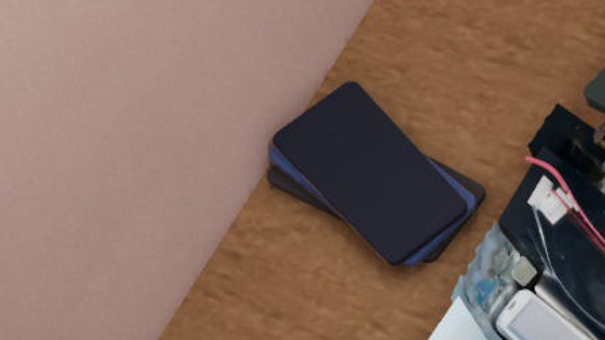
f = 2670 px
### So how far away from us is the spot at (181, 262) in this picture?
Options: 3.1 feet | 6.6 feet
6.6 feet

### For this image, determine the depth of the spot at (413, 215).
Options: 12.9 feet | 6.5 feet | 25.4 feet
6.5 feet

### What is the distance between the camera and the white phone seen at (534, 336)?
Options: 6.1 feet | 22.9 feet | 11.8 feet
6.1 feet

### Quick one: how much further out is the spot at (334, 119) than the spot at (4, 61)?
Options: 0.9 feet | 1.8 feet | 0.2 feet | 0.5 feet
0.9 feet

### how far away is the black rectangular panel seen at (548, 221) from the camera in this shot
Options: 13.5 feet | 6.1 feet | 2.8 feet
6.1 feet

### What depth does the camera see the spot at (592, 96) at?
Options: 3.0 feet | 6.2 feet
6.2 feet

